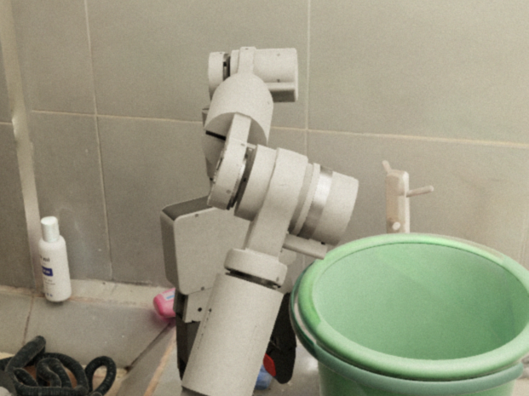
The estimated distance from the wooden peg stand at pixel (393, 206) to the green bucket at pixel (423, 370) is 0.41m.
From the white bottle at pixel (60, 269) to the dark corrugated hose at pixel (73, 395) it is 0.25m.
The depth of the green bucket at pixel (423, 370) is 1.30m.
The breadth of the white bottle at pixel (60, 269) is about 0.05m.
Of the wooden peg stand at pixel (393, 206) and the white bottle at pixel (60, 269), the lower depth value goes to the wooden peg stand.
